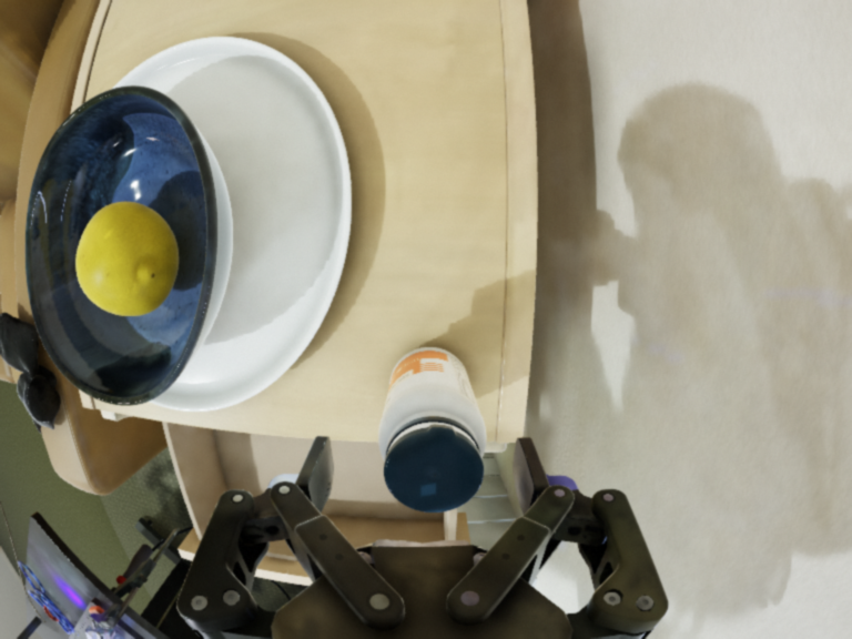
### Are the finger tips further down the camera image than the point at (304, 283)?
Yes.

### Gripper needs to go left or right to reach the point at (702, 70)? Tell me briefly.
Going by the photo, right.

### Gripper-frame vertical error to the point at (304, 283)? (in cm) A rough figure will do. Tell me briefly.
It's 7 centimetres up in the gripper's frame.

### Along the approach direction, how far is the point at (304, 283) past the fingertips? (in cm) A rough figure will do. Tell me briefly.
6 centimetres or so.

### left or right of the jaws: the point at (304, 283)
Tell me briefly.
It's left for the point at (304, 283).

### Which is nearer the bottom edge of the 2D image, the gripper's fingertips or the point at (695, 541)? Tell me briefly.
The point at (695, 541) is nearer the bottom of the 2D image than the gripper's fingertips.

